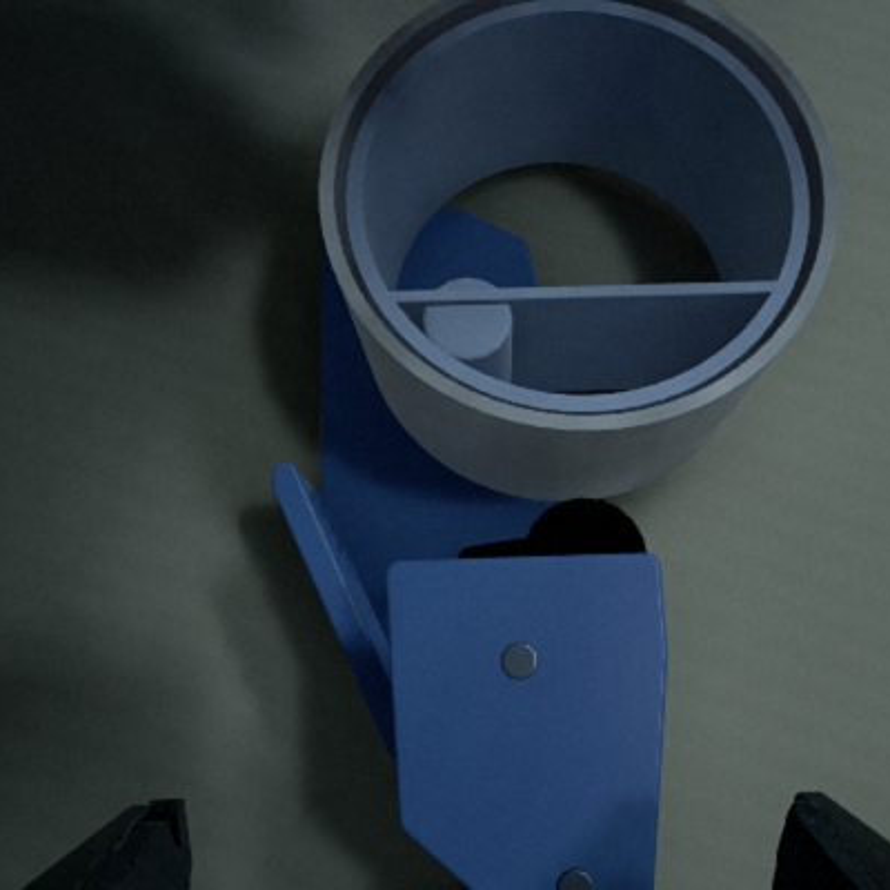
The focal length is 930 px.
The distance from the fingertips to the blue tape dispenser at (530,630) is 35 mm.
The distance from the fingertips to the surface at (499,350) is 74 mm.
The distance from the fingertips to the surface at (624,528) is 52 mm.
